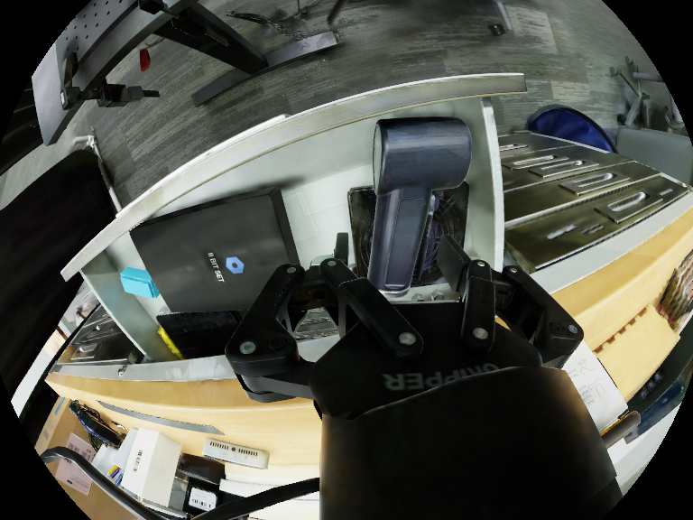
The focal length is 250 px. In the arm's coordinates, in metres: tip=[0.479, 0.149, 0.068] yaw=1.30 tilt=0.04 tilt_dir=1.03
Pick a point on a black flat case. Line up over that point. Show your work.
Black flat case: pixel (228, 269)
Where the gripper would land: (381, 217)
Error right in the picture: about -0.149 m
Error up in the picture: about -0.056 m
Picture right, in the arm's axes = (cos(yaw), sin(yaw)) = (cos(1.30), sin(1.30)) = (0.267, 0.964)
Picture up, in the arm's axes = (-sin(yaw), cos(yaw)) = (-0.964, 0.267)
Move = error right * picture right + error up * picture up = -0.149 * (0.267, 0.964) + (-0.056) * (-0.964, 0.267) = (0.014, -0.159) m
Target = tip + move = (0.479, 0.149) + (0.014, -0.159) = (0.493, -0.010) m
Length of the move = sqrt(0.014^2 + (-0.159)^2) = 0.160 m
Lined up to begin with (within 0.02 m)? 0.160 >= 0.02, so no
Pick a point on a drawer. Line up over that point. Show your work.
Drawer: pixel (533, 198)
Where the gripper would land: (381, 217)
Error right in the picture: about 0.262 m
Error up in the picture: about 0.004 m
Picture right, in the arm's axes = (cos(yaw), sin(yaw)) = (cos(1.30), sin(1.30)) = (0.267, 0.964)
Picture up, in the arm's axes = (-sin(yaw), cos(yaw)) = (-0.964, 0.267)
Move = error right * picture right + error up * picture up = 0.262 * (0.267, 0.964) + 0.004 * (-0.964, 0.267) = (0.066, 0.254) m
Target = tip + move = (0.479, 0.149) + (0.066, 0.254) = (0.545, 0.403) m
Length of the move = sqrt(0.066^2 + 0.254^2) = 0.262 m
Lined up to begin with (within 0.02 m)? 0.262 >= 0.02, so no
